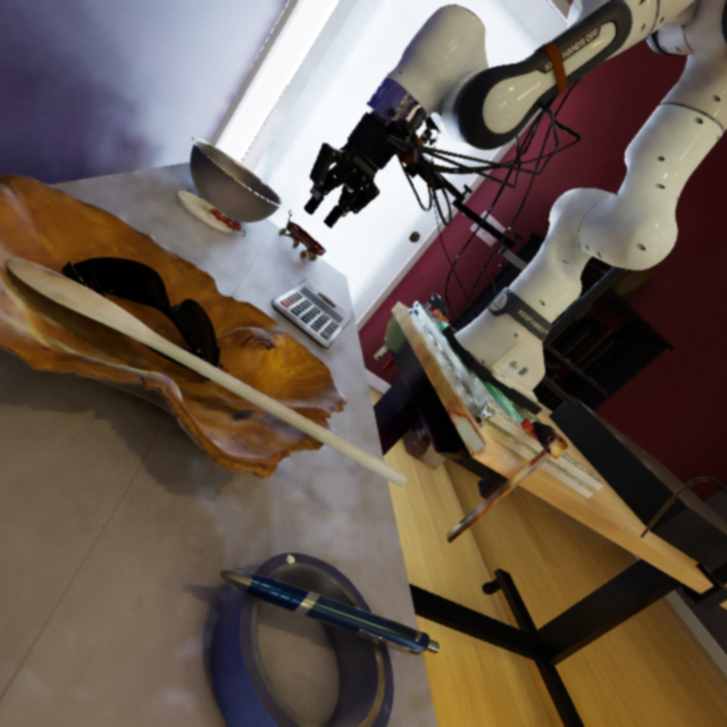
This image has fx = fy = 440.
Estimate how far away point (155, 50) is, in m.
0.57
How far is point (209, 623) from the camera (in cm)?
21.8
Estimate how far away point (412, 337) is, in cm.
102.0
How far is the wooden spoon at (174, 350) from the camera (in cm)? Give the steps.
Physical span ≈ 29.9 cm
Edge pixels: (7, 260), (405, 474)
Apparent span = √((405 − 7)² + (474 − 260)²) = 452 px
Depth = focal length × physical span / apparent span = 440 × 29.9 / 452 = 29.1 cm
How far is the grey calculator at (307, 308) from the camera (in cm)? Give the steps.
Physical span ≈ 10.0 cm
Edge pixels: (287, 292), (339, 334)
Apparent span = √((339 − 287)² + (334 − 292)²) = 67 px
Depth = focal length × physical span / apparent span = 440 × 10.0 / 67 = 65.7 cm
